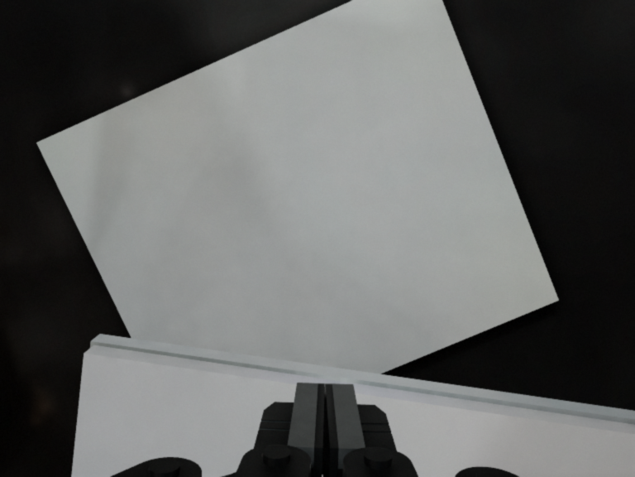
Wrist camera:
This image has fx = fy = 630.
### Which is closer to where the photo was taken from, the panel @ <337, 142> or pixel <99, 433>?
I'd say pixel <99, 433>.

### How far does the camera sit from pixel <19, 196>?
44 centimetres, roughly.

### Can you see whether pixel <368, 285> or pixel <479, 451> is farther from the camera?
Pixel <368, 285> is further.

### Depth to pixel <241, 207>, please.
Maybe 42 centimetres.

